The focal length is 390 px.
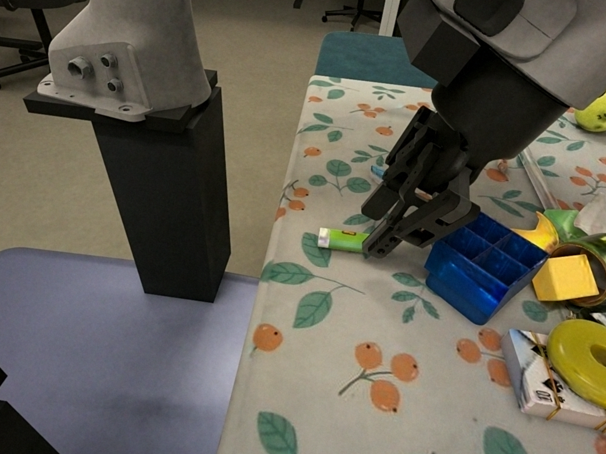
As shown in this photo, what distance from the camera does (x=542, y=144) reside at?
0.56 metres

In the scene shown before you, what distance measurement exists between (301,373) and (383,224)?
0.13m

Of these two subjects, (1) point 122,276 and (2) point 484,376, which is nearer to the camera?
(2) point 484,376

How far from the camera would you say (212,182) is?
0.64 meters

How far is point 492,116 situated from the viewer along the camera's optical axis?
0.23 metres

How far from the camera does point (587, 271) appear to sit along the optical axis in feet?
1.02

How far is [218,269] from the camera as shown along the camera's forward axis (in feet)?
2.54

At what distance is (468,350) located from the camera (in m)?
0.30

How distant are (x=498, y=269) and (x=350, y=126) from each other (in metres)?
0.31

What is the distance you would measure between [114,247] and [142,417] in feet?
2.75

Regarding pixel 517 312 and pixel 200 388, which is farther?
pixel 200 388

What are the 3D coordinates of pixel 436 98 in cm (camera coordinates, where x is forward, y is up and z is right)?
(25.6, 8.6, 8.9)

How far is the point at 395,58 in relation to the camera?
78.2cm

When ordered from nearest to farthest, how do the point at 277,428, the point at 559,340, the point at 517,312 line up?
the point at 277,428 < the point at 559,340 < the point at 517,312

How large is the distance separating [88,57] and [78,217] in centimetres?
109.6

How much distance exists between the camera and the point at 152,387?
639mm

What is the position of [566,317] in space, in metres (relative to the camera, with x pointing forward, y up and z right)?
(0.328, -0.078, 0.226)

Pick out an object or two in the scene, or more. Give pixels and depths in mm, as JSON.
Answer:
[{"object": "clear plastic tube", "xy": [544, 191], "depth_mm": 447}, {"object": "green glue stick", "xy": [351, 243], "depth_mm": 353}, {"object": "yellow cube block", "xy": [562, 278], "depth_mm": 311}]
